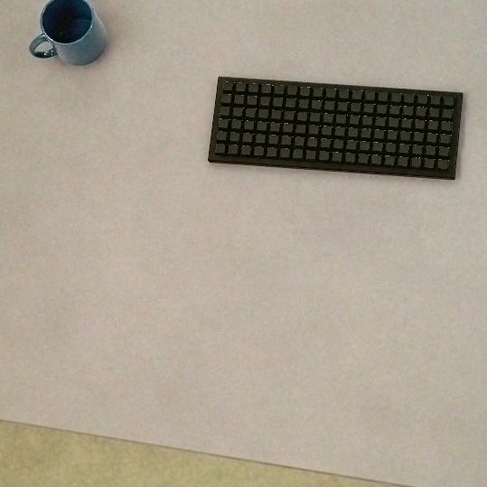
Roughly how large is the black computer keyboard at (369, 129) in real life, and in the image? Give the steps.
Physical size ≈ 35.8 cm
Edges: (213, 118), (459, 136)
Apparent size = √((459 - 213)² + (136 - 118)²) = 247 px
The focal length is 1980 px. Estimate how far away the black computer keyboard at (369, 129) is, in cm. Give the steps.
Distance from the camera = focal length × physical size / apparent size = 1980 × 35.8 / 247 = 287.0 cm
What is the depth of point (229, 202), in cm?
286.4
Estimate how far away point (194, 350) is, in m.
2.817
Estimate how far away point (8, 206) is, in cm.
289.8
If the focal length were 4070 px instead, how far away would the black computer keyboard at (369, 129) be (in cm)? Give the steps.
Distance from the camera = focal length × physical size / apparent size = 4070 × 35.8 / 247 = 589.9 cm
